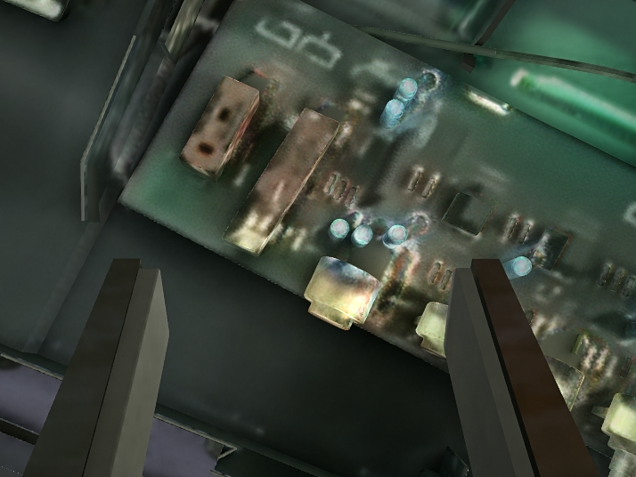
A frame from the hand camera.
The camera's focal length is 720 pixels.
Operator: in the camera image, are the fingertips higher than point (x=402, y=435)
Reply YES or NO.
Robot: YES
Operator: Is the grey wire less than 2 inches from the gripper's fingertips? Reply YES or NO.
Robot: NO
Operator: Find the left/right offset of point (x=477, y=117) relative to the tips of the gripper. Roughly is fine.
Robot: right: 2 inches
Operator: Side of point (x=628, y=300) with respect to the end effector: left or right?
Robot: right
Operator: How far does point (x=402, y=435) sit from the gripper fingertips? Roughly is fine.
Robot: 4 inches
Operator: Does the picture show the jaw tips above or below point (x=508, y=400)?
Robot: above
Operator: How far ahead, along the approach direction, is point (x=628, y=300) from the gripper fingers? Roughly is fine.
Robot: 3 inches
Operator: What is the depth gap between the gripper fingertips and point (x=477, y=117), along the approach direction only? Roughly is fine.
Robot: 4 inches
